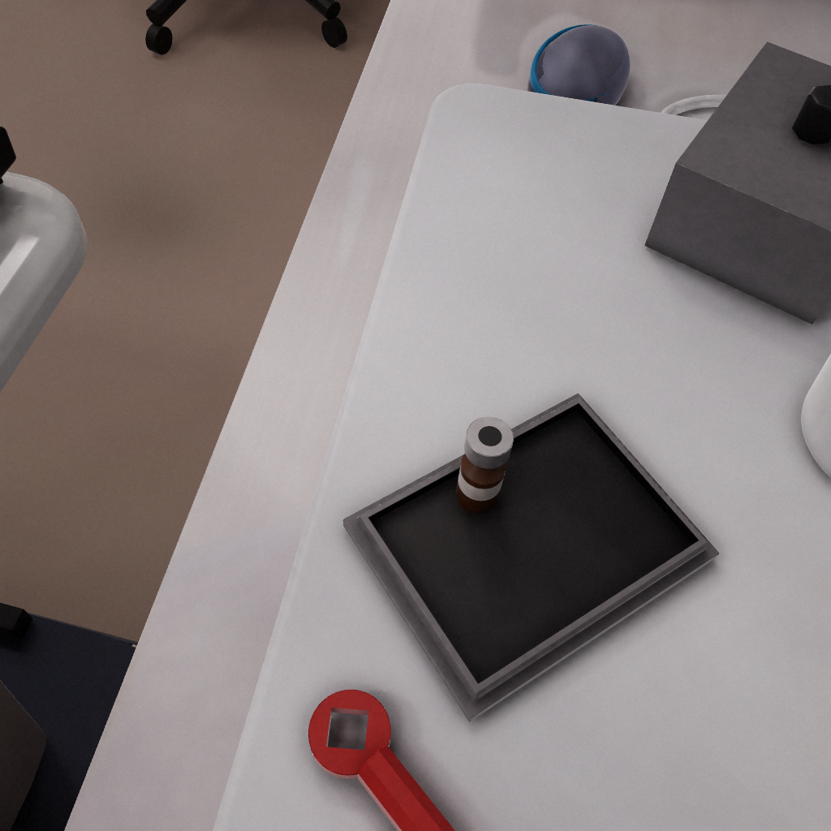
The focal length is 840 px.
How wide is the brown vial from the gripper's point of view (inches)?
Approximately 0.6 inches.
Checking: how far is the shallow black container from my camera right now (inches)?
Depth: 11.6 inches.
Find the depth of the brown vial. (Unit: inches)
Around 11.5 inches.
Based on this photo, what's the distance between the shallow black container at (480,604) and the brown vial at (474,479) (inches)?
1.7 inches or so.
